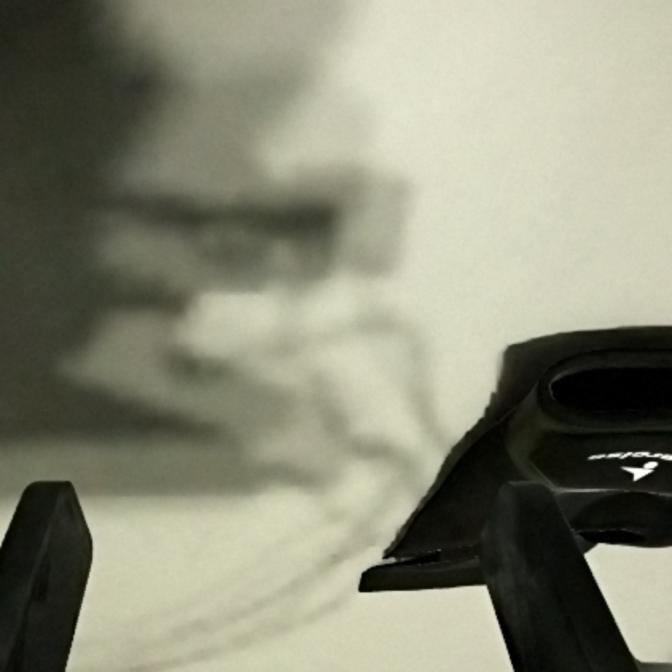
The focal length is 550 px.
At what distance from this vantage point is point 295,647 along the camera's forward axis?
0.331 m

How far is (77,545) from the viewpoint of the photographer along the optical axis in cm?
8.3

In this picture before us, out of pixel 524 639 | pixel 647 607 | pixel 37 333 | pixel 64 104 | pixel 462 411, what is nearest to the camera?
pixel 524 639

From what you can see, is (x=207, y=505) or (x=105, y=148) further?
(x=207, y=505)

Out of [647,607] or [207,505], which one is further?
[647,607]

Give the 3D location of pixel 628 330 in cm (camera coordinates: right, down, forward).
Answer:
(10.0, 0.0, 20.8)

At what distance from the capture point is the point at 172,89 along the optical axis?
139 millimetres

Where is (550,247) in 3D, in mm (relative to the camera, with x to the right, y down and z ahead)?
(64, -25, 183)

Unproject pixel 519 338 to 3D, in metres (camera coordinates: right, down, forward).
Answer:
(0.063, 0.002, 0.203)

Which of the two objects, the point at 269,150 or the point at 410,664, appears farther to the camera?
the point at 410,664

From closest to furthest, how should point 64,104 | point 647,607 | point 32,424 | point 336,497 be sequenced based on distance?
point 64,104, point 32,424, point 336,497, point 647,607

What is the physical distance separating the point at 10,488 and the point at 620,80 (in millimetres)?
248

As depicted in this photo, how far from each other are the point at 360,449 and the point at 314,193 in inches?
4.34

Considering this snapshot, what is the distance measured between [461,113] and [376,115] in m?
0.022

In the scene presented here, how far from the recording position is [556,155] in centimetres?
16.6

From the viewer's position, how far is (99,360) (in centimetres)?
18.2

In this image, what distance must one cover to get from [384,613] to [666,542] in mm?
150

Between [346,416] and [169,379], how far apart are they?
0.069 metres

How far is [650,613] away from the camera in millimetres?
353

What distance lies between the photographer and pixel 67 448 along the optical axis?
20.4 centimetres

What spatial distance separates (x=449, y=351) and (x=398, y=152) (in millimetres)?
74

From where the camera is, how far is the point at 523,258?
0.184 m

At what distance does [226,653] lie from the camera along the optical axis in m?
0.327
